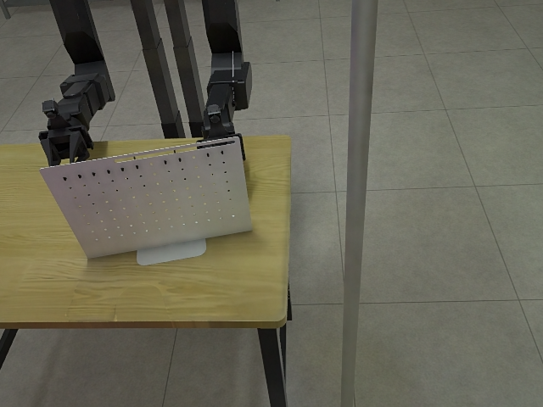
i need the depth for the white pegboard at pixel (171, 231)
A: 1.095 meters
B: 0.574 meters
A
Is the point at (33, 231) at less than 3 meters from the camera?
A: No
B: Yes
B
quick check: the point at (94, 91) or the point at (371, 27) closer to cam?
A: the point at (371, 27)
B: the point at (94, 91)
A
